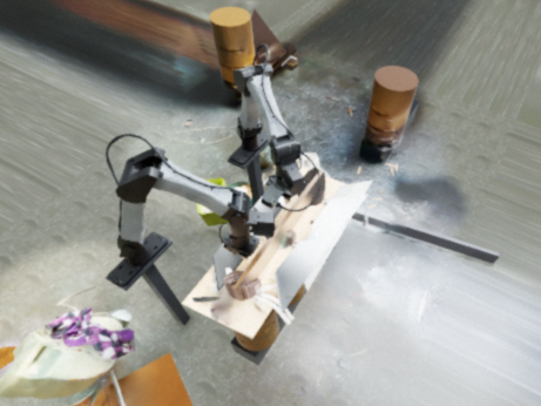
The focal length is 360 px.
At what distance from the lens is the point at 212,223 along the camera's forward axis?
6.308 ft

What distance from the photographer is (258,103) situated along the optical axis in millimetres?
1119

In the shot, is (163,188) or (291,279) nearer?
(163,188)

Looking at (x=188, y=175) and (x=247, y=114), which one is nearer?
(x=188, y=175)

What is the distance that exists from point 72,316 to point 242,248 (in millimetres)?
755

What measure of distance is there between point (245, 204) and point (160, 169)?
0.719ft

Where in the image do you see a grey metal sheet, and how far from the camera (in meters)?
[310, 249], 1.148 meters

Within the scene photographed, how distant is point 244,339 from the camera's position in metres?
1.270

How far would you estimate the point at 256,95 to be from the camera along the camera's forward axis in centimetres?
111.0

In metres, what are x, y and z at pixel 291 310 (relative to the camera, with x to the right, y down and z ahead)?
(0.090, 0.476, 1.540)

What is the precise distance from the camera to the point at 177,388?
4.568ft

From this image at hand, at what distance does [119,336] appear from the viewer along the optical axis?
1.407 meters

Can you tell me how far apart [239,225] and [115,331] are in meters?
0.851

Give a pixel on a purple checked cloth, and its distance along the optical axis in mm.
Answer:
(83,326), 1386 mm

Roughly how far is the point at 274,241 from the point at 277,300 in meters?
0.195

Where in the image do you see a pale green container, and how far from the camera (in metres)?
(45, 359), 1.244 metres

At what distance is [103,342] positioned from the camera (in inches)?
53.27

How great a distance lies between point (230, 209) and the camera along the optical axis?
945 millimetres

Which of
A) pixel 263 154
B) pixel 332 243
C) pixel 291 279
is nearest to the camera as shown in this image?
pixel 291 279

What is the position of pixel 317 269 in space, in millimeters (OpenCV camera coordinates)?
(146, 208, 1098)
